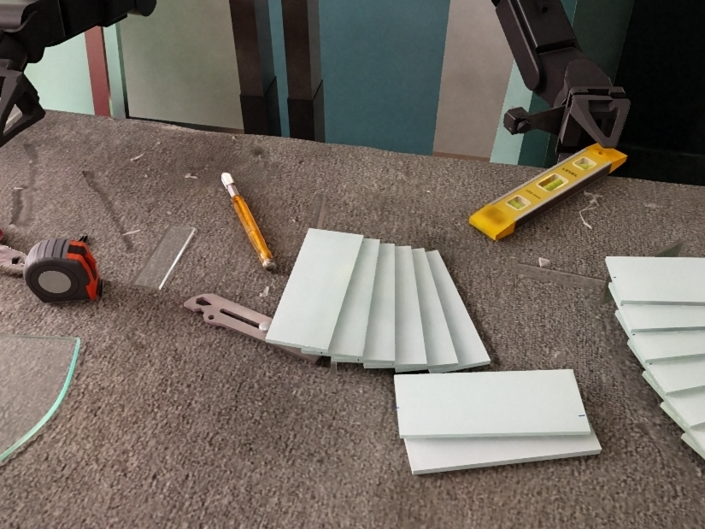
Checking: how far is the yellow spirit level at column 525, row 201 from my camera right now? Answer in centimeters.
80.0 centimetres
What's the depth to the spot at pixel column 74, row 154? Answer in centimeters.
90.7 centimetres
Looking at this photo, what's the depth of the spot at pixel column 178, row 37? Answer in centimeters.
209.9 centimetres
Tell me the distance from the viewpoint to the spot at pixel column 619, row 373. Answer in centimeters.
64.8 centimetres
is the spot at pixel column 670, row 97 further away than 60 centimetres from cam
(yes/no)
yes
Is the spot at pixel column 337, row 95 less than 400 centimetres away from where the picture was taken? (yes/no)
yes
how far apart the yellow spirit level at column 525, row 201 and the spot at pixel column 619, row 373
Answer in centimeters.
23.1 centimetres
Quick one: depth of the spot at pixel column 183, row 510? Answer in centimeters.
54.6 centimetres
